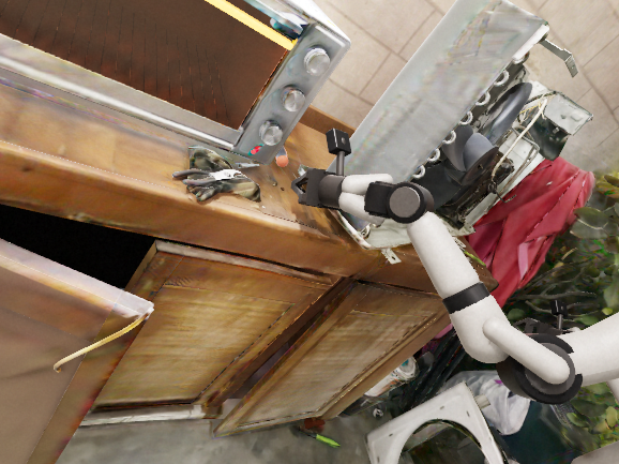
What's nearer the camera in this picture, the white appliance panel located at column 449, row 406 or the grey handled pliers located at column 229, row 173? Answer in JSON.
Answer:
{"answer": "grey handled pliers"}
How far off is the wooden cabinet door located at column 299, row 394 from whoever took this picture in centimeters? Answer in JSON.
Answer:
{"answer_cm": 135.1}
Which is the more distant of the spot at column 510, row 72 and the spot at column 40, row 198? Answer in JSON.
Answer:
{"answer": "spot at column 510, row 72"}
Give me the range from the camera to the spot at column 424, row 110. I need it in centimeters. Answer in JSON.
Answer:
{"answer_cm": 74.5}
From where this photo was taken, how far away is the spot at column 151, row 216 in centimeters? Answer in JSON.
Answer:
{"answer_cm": 63.2}
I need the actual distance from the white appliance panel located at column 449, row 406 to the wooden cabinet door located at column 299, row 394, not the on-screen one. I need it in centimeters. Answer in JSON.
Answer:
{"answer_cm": 60.6}
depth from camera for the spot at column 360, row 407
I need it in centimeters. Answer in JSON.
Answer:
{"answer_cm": 169.2}
